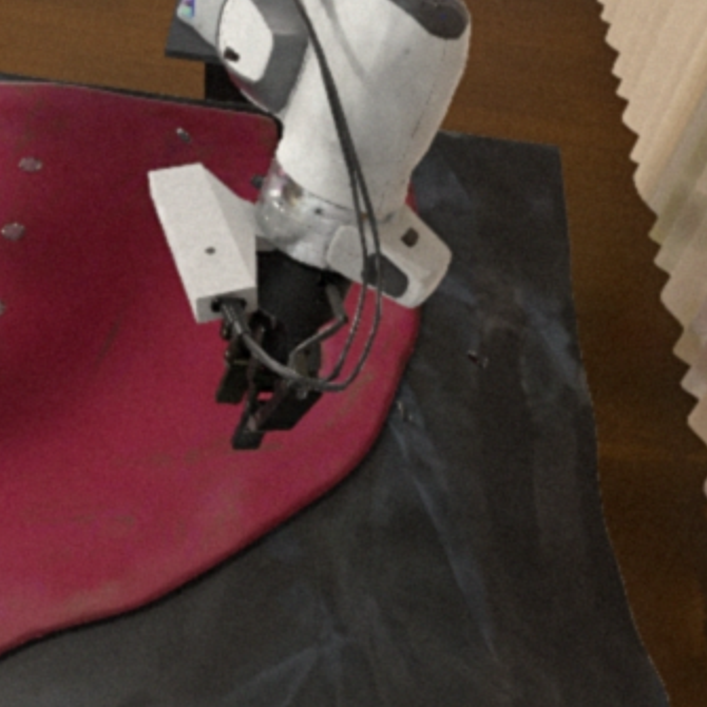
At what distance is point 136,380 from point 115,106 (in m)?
0.385

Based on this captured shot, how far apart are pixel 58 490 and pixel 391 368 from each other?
0.328 m

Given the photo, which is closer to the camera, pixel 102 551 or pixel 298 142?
pixel 298 142

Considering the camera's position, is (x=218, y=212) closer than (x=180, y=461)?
Yes

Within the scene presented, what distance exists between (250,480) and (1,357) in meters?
0.259

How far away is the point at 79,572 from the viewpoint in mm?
804

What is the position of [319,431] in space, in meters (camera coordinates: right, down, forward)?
(-0.031, 0.071, 0.915)

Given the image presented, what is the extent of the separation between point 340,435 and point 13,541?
0.293 meters

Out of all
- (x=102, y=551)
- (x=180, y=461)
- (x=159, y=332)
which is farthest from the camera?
(x=159, y=332)

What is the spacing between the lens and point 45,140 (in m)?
1.089

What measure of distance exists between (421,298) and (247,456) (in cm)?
32.4

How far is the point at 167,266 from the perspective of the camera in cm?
100.7

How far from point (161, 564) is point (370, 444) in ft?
0.712

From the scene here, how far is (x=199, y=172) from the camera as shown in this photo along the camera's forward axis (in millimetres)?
658

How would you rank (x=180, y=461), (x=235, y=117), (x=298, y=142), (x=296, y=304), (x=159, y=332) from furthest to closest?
(x=235, y=117) > (x=159, y=332) > (x=180, y=461) > (x=296, y=304) > (x=298, y=142)

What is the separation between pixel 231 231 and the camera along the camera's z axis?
61.5 cm

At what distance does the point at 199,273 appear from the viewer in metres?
0.585

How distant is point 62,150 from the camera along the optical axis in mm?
1084

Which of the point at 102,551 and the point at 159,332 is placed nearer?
the point at 102,551

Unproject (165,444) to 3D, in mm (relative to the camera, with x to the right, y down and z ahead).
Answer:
(-166, 80, 885)

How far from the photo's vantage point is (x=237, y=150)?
112.1 cm

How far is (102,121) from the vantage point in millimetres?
1121

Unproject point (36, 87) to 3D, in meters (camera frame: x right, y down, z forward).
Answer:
(-0.365, -0.306, 1.138)
